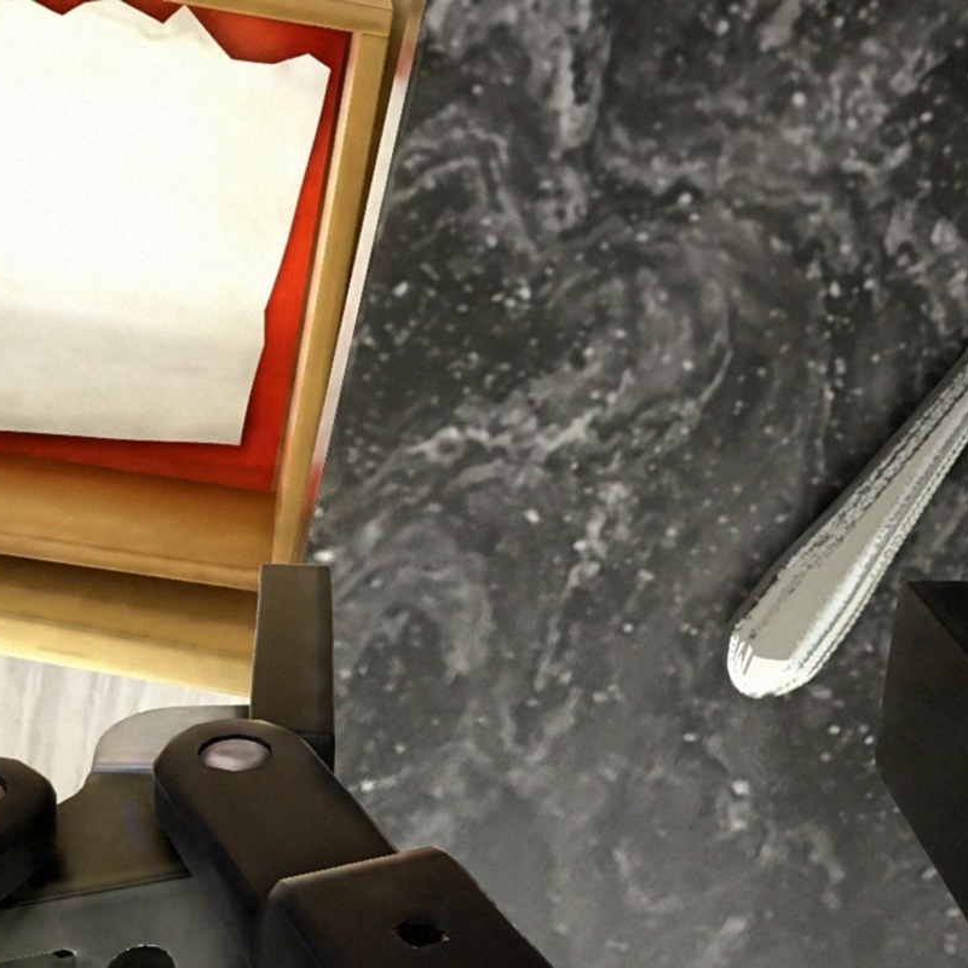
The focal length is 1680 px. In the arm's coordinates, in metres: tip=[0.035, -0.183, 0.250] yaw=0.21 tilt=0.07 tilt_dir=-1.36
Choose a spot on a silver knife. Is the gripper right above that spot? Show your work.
Silver knife: pixel (843, 557)
Spot straight below the gripper: (474, 233)
Error right in the image ≈ 0.076 m
Error up in the image ≈ -0.061 m
Image right, in the arm's axes = (cos(yaw), sin(yaw)) = (cos(0.21), sin(0.21)) = (0.978, 0.208)
Image up, in the arm's axes = (-sin(yaw), cos(yaw)) = (-0.208, 0.978)
Move = error right × image right + error up × image up = 0.076 × (0.978, 0.208) + (-0.061) × (-0.208, 0.978) = (0.087, -0.044) m
Goal = tip + move = (0.035, -0.183) + (0.087, -0.044) = (0.122, -0.227) m
Length of the move = √(0.087² + (-0.044)²) = 0.097 m
Lined up (within 0.02 m)? 0.097 ≥ 0.02, so no
